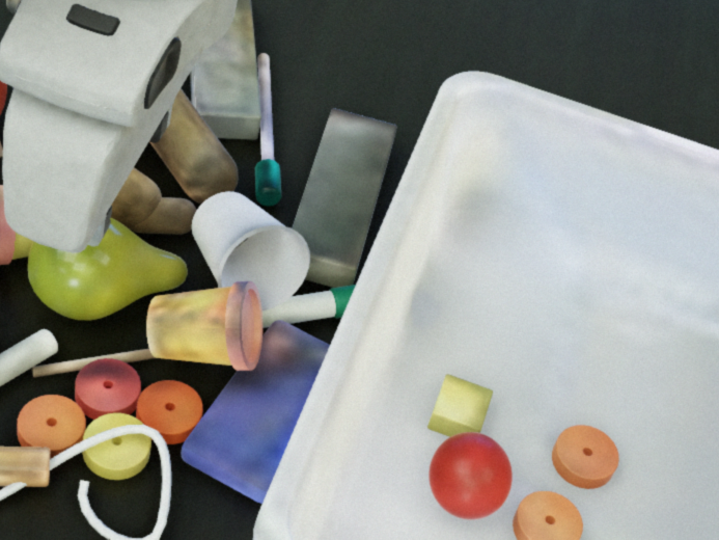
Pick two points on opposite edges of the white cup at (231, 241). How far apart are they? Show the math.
True span ≈ 7.7 cm
Edges: (194, 216), (298, 287)
Span in the image = √((298 - 194)² + (287 - 216)²) = 126 px
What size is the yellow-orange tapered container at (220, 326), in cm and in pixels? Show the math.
True span ≈ 6.7 cm
Edges: (146, 326), (262, 326)
Span in the image = 262 - 146 = 116 px
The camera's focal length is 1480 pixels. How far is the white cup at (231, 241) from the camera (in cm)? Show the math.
Depth = focal length · true span / span in the image = 1480 · 7.7 / 126 = 90.4 cm
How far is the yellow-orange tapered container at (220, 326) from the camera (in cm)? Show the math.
Depth = focal length · true span / span in the image = 1480 · 6.7 / 116 = 85.5 cm
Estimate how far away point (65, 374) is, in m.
0.822
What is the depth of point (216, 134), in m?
0.956
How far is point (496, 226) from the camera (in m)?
0.935
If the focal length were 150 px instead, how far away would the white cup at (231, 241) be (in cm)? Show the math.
Depth = focal length · true span / span in the image = 150 · 7.7 / 126 = 9.2 cm
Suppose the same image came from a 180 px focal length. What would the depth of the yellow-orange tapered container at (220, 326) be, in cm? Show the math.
Depth = focal length · true span / span in the image = 180 · 6.7 / 116 = 10.4 cm
